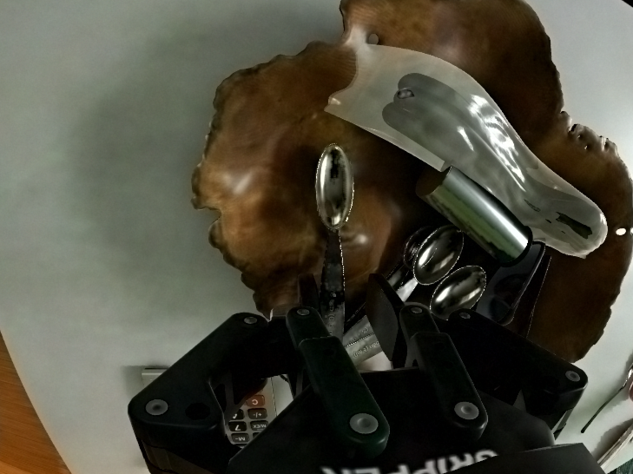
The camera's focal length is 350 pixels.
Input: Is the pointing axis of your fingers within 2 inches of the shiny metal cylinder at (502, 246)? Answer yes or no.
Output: No.
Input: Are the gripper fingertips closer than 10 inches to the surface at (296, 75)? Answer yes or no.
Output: Yes.
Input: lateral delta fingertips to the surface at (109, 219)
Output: 5.6 inches left, roughly.
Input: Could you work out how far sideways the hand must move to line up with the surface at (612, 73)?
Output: It comes to 10.0 inches right.
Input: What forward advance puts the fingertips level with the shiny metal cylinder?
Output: About 0.7 inches, forward only.
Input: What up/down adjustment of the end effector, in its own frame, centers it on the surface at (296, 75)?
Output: You'd move 4.0 inches up.
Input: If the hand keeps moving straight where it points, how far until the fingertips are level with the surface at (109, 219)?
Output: Around 2.3 inches forward.
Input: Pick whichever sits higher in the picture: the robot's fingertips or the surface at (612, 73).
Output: In the picture, the surface at (612, 73) appears higher than the robot's fingertips.
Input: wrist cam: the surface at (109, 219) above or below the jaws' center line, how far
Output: That's 0.9 inches up, gripper frame.
